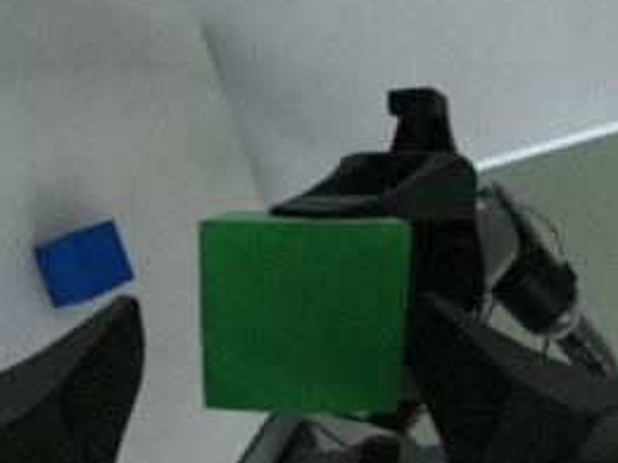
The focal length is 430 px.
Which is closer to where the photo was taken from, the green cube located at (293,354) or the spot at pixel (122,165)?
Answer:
the green cube located at (293,354)
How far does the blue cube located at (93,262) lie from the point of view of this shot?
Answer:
approximately 27.1 cm
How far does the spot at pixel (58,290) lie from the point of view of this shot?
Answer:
approximately 27.1 cm
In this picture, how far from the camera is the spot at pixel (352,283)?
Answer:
approximately 9.8 cm
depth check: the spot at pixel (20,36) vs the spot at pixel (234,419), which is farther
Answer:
the spot at pixel (234,419)
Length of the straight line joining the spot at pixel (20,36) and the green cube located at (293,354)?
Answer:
approximately 37.4 cm
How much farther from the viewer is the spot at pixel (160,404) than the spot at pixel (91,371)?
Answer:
approximately 28.1 cm
